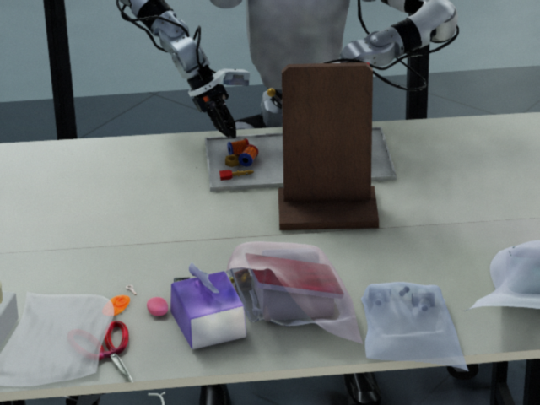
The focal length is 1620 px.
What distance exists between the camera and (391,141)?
3.26 meters

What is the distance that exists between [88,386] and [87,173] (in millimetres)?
672

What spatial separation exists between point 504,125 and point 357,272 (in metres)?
0.61

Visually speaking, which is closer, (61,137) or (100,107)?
(61,137)

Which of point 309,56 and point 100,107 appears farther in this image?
point 100,107

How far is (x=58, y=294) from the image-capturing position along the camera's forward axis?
2.83m

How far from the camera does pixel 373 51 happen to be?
120.95 inches

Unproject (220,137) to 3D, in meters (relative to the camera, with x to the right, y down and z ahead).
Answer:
(-0.099, -0.130, 3.267)

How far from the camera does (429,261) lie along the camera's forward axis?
289.1 cm

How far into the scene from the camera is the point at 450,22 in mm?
3118

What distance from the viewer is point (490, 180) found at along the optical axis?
3.12m

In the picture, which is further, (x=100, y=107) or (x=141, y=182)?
(x=100, y=107)

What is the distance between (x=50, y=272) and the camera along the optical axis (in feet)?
9.46

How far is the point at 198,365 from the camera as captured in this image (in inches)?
104.12

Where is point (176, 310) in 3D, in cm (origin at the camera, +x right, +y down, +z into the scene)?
(-15.6, 18.0, 272.0)

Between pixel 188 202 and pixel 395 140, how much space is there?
0.47 m

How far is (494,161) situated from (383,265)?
1.408 ft
